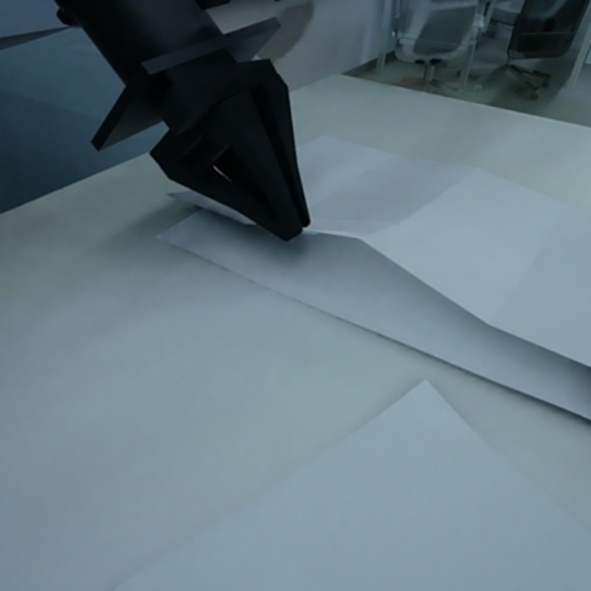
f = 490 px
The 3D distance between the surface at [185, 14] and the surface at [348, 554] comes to 24 cm.
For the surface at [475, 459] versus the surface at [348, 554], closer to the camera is the surface at [348, 554].
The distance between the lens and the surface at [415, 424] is 21 cm.
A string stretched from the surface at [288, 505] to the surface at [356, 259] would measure 17 cm.
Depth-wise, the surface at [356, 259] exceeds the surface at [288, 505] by 13 cm.
